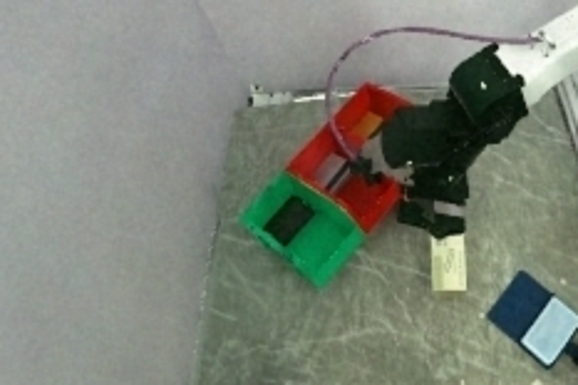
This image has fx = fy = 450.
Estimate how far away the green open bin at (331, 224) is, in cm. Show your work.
True span ~ 18.6 cm
Edge pixels: (263, 191), (344, 260)
Span in the image = sqrt((344 - 263)**2 + (260 - 191)**2) = 106 px
Distance = focal length * true span / span in the image = 450 * 18.6 / 106 = 79.0 cm
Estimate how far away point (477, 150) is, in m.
0.460
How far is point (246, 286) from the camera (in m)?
0.825
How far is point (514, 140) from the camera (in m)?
0.741
